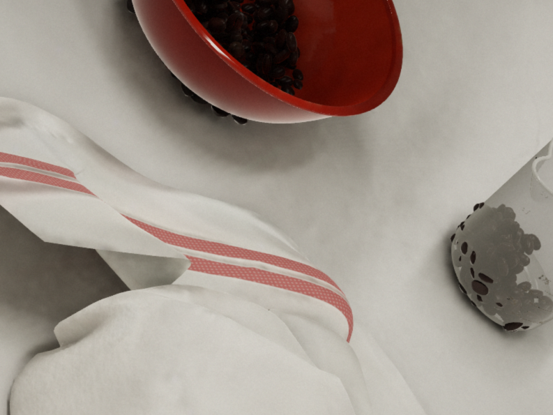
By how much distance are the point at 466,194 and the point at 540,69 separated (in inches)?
5.75

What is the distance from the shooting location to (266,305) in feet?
3.53

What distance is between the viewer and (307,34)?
123.7cm

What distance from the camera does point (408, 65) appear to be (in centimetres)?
131.1

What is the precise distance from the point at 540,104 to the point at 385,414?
1.005ft

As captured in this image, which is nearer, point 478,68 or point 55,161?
point 55,161

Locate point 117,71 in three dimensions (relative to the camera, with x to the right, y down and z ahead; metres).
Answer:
(-0.076, -0.065, 1.149)

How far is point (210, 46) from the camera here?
43.64 inches

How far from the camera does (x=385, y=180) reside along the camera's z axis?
1.24 metres

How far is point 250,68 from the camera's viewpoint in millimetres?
1201

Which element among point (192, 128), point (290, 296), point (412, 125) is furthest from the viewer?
point (412, 125)

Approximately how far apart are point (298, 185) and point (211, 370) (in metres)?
0.22

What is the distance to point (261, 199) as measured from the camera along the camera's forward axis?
3.831 ft

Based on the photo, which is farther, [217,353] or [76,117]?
[76,117]

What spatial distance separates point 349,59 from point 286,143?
0.185ft

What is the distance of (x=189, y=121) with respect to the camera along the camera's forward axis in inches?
45.83

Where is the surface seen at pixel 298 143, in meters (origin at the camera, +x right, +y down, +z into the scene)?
(0.011, -0.032, 1.210)
